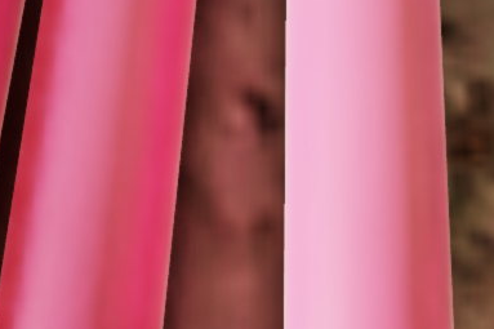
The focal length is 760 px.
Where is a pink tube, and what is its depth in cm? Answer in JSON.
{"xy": [108, 14], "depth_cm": 11.6}
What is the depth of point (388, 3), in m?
0.111
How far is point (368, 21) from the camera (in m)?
0.110
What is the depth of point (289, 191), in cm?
11.3
